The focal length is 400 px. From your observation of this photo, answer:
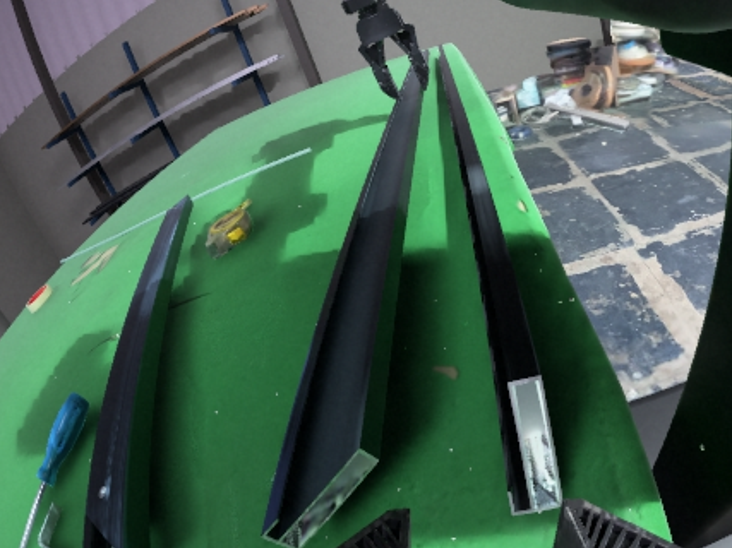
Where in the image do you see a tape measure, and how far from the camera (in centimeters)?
(232,228), 47.7 centimeters

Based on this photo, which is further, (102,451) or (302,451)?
(102,451)

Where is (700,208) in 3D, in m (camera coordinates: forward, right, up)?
(1.295, 1.433, 0.278)

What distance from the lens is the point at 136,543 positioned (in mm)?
175

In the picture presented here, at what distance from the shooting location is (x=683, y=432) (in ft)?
1.07

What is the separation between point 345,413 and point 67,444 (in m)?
0.30

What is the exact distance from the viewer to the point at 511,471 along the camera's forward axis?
15.8cm

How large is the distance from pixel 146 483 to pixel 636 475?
28.7 centimetres

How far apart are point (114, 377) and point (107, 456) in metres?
0.09

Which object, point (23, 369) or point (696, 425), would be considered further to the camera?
point (23, 369)

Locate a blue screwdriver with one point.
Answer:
(71,432)

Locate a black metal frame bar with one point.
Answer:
(345,389)

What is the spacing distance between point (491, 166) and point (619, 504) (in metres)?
0.35

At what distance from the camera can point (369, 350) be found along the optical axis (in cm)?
20.8

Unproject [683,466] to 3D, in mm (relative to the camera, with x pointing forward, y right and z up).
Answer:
(328, 358, -236)

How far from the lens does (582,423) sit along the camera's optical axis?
0.16m

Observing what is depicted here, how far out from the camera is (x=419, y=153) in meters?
0.51

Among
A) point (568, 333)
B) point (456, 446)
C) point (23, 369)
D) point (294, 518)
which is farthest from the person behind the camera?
point (23, 369)

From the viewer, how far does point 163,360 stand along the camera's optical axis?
1.145 ft

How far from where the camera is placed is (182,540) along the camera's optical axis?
189mm
